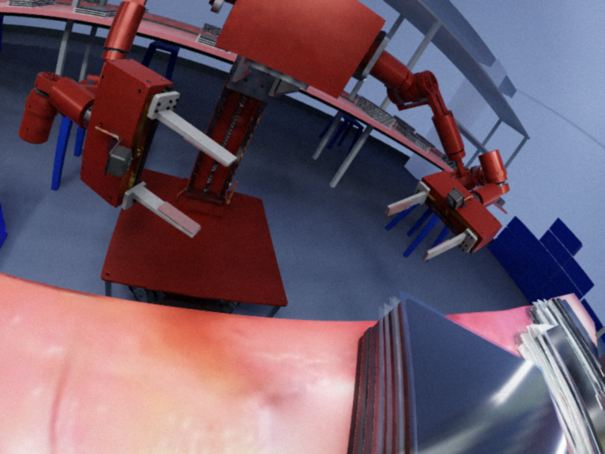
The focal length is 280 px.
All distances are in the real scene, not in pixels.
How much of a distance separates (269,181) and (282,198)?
19.0 centimetres

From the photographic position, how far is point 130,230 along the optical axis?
76.0 centimetres

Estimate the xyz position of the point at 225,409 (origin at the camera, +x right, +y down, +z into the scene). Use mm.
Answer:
(-44, 104, 135)

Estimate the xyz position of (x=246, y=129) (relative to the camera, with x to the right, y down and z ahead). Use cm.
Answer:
(-18.0, -31.5, 87.0)

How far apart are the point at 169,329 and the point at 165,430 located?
65 millimetres

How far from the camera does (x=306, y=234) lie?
1752 millimetres

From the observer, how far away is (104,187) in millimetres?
288

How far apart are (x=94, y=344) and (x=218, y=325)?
84mm

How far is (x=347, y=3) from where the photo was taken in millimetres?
460

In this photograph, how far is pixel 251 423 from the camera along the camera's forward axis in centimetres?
13.5

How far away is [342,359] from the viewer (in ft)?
0.67

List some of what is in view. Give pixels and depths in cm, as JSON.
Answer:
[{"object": "dark tablet", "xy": [389, 336], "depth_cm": 18.2}]

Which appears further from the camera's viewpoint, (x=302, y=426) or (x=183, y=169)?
(x=183, y=169)

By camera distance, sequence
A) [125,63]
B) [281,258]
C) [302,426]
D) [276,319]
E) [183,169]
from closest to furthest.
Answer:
[302,426], [276,319], [125,63], [281,258], [183,169]

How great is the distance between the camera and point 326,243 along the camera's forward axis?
1.79 m

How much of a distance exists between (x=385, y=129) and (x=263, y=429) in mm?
1903

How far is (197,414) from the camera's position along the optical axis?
0.409 feet

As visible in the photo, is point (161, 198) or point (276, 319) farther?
point (161, 198)
